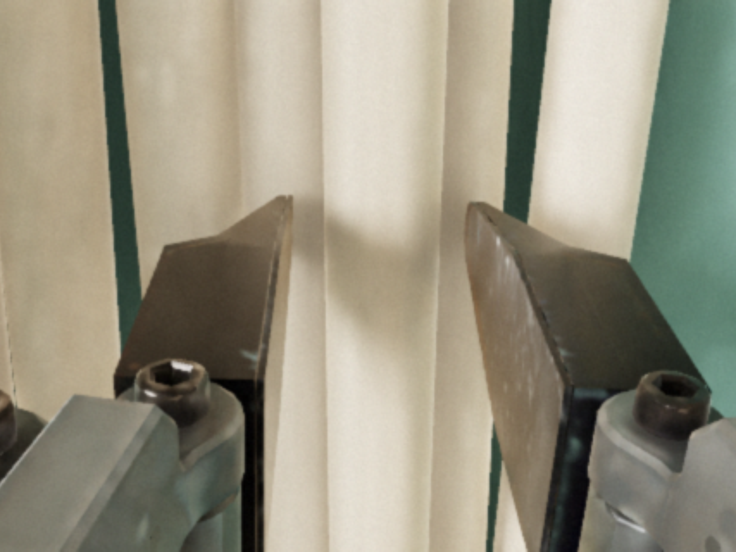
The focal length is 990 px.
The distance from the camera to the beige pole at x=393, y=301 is one hundred thirty-one millimetres.
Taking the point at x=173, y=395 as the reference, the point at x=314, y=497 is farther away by eighty-seven millimetres.
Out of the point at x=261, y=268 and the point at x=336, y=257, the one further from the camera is the point at x=336, y=257.
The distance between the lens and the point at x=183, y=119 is one hundred twenty-nine millimetres.
